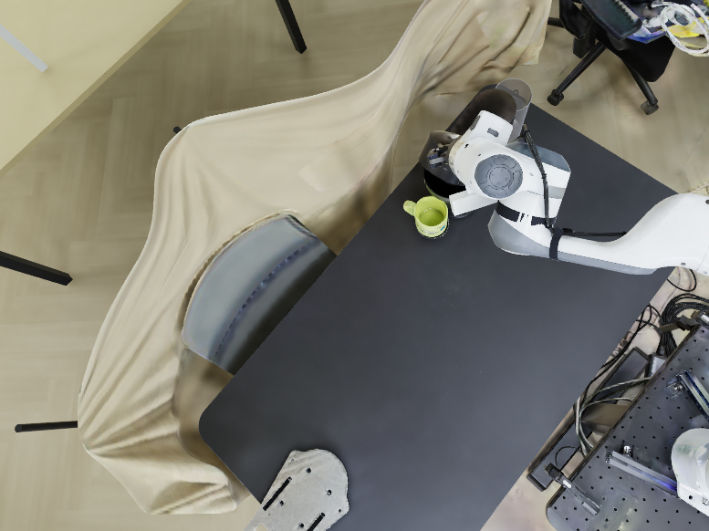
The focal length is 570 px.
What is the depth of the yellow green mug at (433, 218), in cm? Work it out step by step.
Real size: about 11.0 cm
Opposite edges: (420, 199), (442, 232)
Apparent size = sqrt((442 - 420)^2 + (232 - 199)^2) = 40 px
Depth = focal length * real size / apparent size = 570 * 11.0 / 40 = 156.8 cm
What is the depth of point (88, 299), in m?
2.496
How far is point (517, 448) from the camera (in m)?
1.372
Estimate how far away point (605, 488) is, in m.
1.291
